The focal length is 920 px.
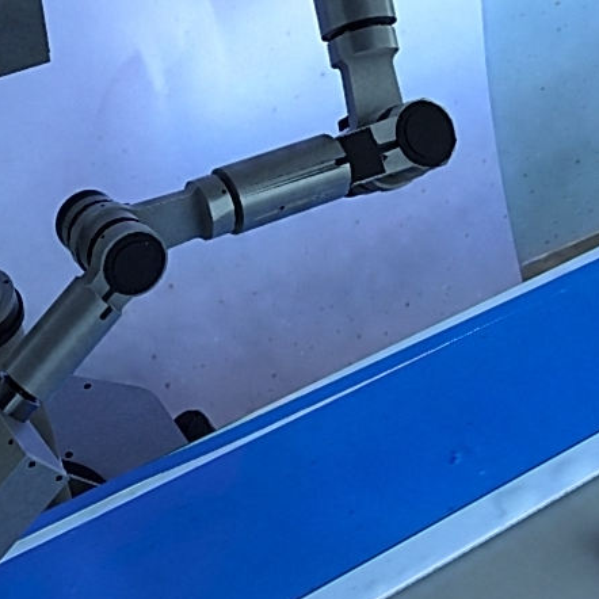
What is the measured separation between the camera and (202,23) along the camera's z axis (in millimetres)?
1536

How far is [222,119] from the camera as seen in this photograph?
1.629 meters

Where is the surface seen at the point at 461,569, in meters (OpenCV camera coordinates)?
(0.109, 0.189, 0.678)

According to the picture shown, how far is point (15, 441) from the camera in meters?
0.562

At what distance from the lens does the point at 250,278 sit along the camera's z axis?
5.716 feet

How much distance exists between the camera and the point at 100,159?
5.043 ft

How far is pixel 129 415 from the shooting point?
4.665ft

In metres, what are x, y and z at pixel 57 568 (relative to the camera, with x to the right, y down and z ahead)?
(-0.181, 0.201, 0.673)

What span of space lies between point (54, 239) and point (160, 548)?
3.130 ft

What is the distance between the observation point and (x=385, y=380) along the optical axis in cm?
82.2

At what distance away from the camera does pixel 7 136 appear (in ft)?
4.719

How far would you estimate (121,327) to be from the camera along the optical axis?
1.638 m

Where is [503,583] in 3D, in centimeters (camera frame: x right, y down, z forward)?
(13.5, 19.4, 66.9)
